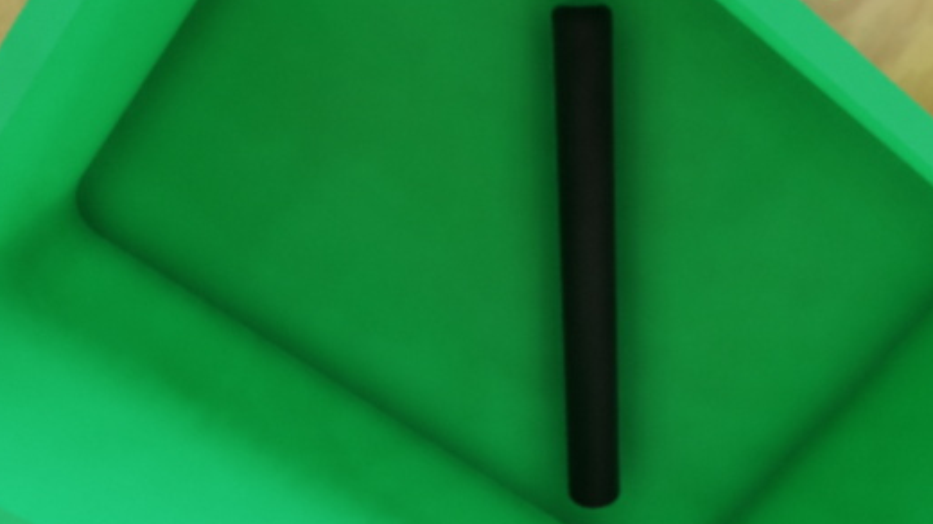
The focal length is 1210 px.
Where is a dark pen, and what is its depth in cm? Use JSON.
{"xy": [580, 85], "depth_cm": 18.7}
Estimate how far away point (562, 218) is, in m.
0.198
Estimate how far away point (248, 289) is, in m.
0.206
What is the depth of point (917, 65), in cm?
20.5
